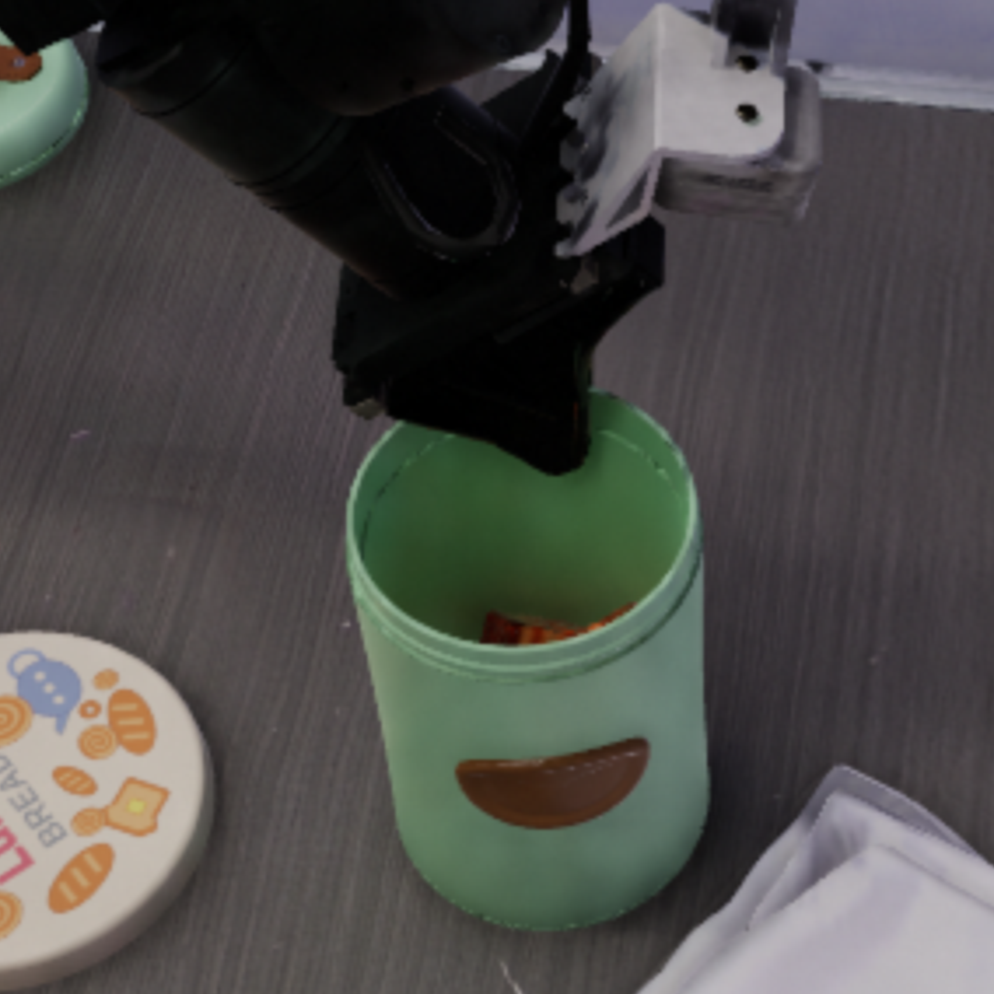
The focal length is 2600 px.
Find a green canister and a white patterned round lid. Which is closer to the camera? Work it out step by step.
Green canister: pixel (558, 750), depth ≈ 77.0 cm
White patterned round lid: pixel (1, 866), depth ≈ 85.3 cm
Depths: 77.0 < 85.3
Closer: green canister
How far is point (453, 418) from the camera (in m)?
0.774
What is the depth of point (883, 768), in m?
0.893
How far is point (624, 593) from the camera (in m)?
0.864
